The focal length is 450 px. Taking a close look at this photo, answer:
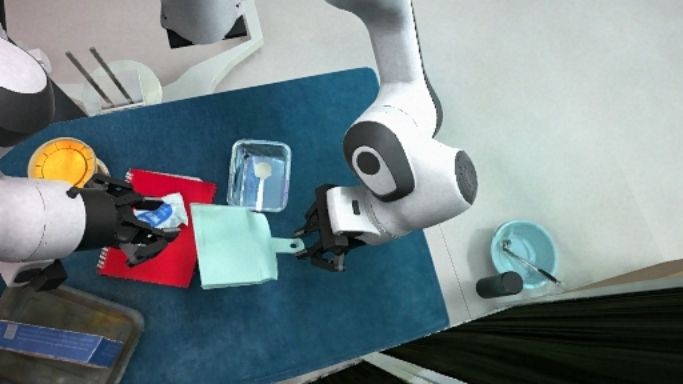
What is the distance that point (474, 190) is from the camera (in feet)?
1.838

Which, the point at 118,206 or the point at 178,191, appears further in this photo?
the point at 178,191

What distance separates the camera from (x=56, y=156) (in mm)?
849

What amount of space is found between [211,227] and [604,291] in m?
0.927

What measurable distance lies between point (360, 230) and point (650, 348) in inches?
15.83

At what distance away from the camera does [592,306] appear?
98.7cm

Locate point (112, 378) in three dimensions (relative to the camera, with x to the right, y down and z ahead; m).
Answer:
(-0.400, 0.326, 0.782)

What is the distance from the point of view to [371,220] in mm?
615

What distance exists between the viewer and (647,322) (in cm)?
70.0

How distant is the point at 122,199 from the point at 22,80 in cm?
22.3

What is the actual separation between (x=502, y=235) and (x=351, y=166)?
1273 mm

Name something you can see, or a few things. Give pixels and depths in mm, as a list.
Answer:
- bowl (40, 150): 842 mm
- light green dustpan (247, 251): 690 mm
- dark flask (498, 287): 1450 mm
- ladle (506, 246): 1683 mm
- clear plastic container (240, 195): 905 mm

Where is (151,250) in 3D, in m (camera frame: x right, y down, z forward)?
(-0.243, 0.074, 0.571)

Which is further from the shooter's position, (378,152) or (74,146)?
(74,146)

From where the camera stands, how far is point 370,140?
0.538 m

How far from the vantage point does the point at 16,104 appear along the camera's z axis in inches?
15.12

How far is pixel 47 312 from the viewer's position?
2.655 ft

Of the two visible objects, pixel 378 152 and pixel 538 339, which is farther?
pixel 538 339
